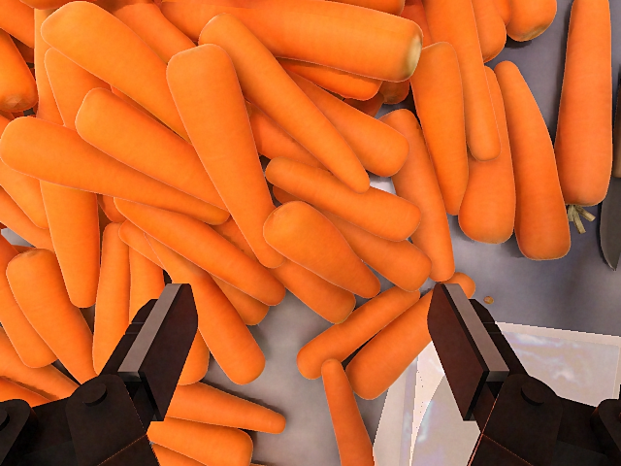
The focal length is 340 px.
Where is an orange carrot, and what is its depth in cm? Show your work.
Position in the image: (157, 225)
Edges: (190, 261), (211, 228)
Size in the image = sqrt((211 - 190)^2 + (261 - 228)^2) = 39 px
True size: about 3.6 cm
Distance from the camera = focal length * true size / size in the image = 340 * 3.6 / 39 = 31.4 cm
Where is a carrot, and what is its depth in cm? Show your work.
Position in the image: (266, 78)
Edges: (210, 20), (361, 194)
Size in the image = sqrt((361 - 210)^2 + (194 - 20)^2) = 230 px
True size: about 16.9 cm
Distance from the camera = focal length * true size / size in the image = 340 * 16.9 / 230 = 25.0 cm
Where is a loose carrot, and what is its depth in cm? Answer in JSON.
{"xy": [588, 114], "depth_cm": 30.0}
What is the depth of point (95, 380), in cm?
8.2
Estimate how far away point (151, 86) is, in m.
0.24
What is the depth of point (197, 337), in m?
0.36
